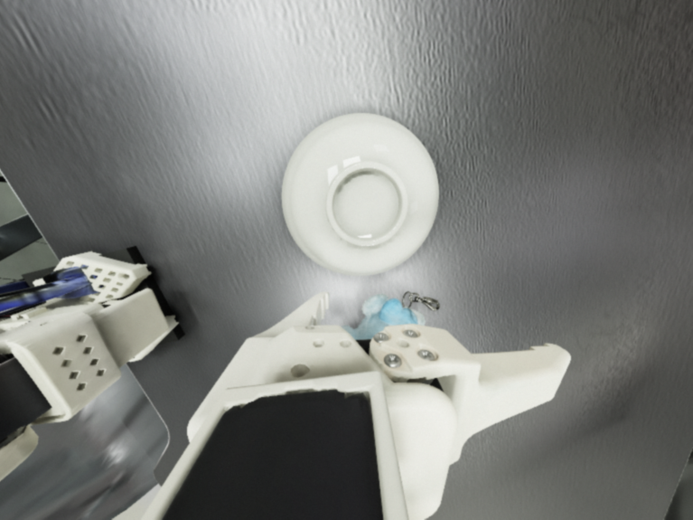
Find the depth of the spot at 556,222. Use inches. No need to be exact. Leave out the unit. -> 8
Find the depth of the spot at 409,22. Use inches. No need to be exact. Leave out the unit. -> 6
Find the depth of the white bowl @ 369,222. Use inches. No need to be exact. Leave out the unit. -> 6
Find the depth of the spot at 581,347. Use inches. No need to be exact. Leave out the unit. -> 10
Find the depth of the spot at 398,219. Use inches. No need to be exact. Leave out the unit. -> 6
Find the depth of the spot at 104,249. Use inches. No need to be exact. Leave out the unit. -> 8
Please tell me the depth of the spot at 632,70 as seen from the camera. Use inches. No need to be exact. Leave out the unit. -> 7
